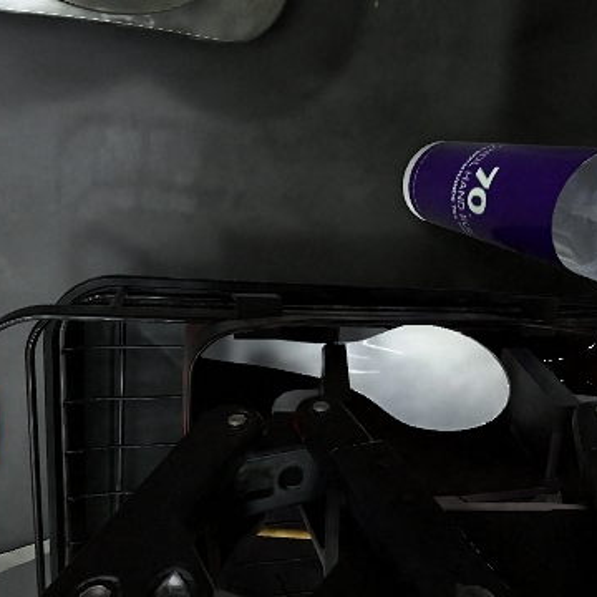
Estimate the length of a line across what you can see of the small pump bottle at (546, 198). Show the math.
True size ≈ 4.4 cm
Endpoints: (527, 256), (564, 146)
Apparent size = sqrt((564 - 527)^2 + (256 - 146)^2) = 116 px
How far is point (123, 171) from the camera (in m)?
0.267
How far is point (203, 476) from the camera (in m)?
0.094
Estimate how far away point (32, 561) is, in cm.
32.2
